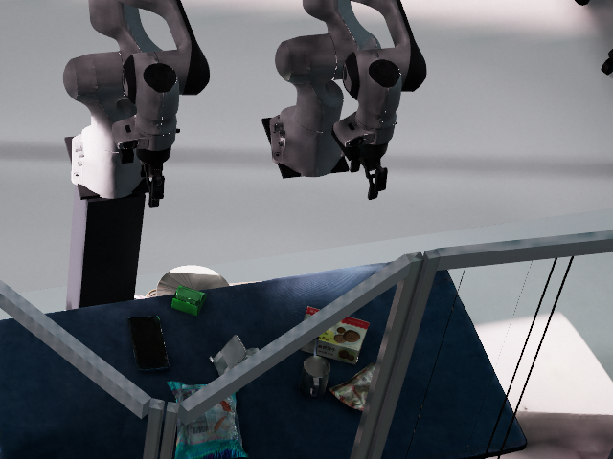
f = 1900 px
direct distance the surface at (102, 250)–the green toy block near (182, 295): 0.8 feet
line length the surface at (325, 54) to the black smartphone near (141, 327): 2.6 feet
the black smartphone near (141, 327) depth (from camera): 14.8 feet
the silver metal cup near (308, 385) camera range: 14.4 feet
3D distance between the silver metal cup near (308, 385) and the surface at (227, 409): 0.7 feet
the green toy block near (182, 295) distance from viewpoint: 14.9 feet
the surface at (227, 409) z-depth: 14.1 feet
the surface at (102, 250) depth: 15.2 feet
